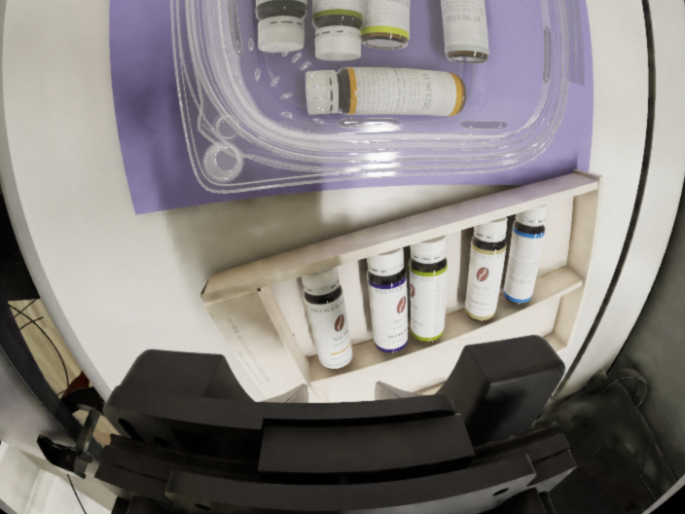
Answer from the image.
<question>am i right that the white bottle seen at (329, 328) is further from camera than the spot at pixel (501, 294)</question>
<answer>No.</answer>
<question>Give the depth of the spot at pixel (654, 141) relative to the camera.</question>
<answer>Approx. 0.179 m.</answer>
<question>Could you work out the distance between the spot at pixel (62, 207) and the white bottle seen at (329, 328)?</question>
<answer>Approx. 0.199 m.</answer>
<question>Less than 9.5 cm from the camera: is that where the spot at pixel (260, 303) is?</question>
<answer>No.</answer>
